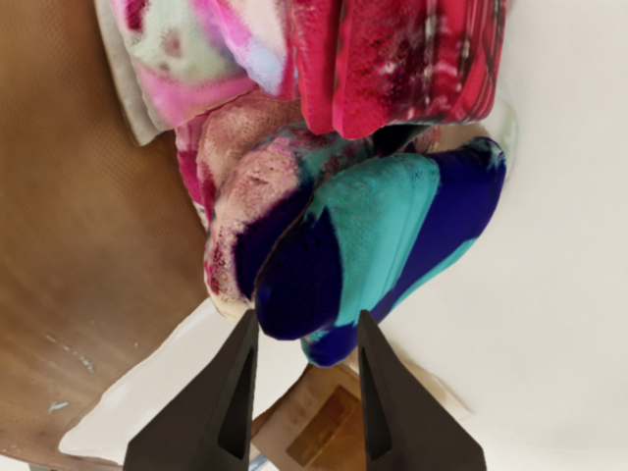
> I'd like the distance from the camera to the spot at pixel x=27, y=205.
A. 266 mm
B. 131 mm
B.
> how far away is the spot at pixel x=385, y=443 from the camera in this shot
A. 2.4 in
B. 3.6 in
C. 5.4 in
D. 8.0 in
B.
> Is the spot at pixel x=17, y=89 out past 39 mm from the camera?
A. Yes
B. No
A.
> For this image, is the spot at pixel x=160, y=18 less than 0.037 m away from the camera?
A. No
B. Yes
A.
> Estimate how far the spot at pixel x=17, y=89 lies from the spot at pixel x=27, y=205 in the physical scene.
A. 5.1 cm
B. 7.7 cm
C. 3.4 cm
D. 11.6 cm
B.
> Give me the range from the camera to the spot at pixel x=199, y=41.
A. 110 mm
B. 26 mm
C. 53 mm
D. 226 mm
A.
